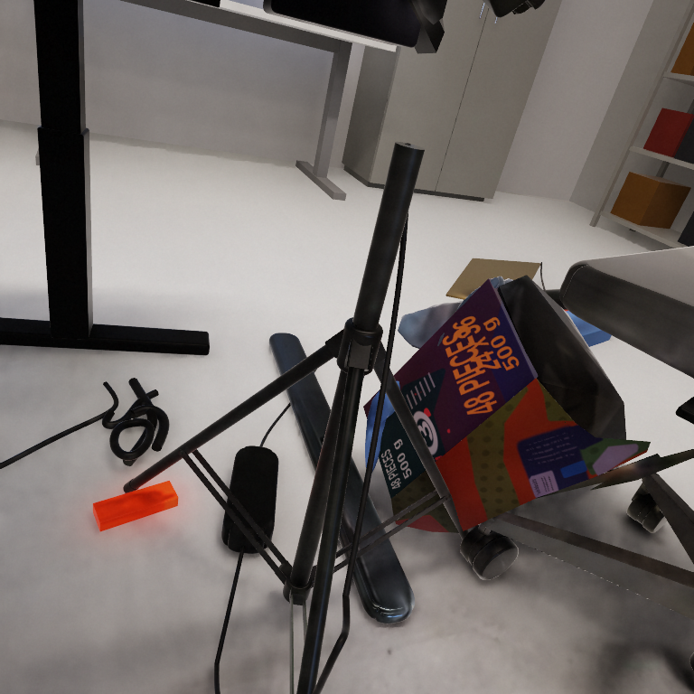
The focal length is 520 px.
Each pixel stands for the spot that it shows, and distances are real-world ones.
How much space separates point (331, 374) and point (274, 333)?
0.182 metres

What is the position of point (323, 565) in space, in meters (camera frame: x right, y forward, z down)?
(-0.021, 0.466, 0.194)

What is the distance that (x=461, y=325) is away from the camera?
732 millimetres

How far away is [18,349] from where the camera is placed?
1.060 m

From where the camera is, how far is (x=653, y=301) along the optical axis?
480 mm

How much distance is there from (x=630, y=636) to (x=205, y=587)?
2.059 feet

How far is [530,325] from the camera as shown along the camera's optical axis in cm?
71.1

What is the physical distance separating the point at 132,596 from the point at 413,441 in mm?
414

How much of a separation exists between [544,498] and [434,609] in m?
0.375

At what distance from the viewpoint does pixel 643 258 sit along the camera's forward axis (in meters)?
0.619

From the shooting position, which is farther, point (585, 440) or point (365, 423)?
point (365, 423)

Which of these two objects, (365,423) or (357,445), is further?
(365,423)

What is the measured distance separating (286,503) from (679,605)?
56.6 centimetres

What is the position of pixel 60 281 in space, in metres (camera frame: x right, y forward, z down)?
(-0.553, 1.008, -0.126)

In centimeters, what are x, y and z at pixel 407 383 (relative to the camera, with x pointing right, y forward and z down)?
(9.1, 79.3, 5.5)

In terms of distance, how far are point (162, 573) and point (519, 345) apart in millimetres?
563

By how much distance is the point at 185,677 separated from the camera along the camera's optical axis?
604mm

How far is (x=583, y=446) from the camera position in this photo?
630 mm

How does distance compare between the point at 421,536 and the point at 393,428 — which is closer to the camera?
the point at 393,428

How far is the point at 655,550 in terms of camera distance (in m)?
0.951

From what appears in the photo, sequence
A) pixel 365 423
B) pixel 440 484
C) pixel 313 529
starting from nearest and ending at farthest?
pixel 313 529
pixel 440 484
pixel 365 423

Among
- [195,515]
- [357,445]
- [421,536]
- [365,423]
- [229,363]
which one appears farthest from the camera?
[229,363]

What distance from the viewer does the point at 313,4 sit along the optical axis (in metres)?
0.337
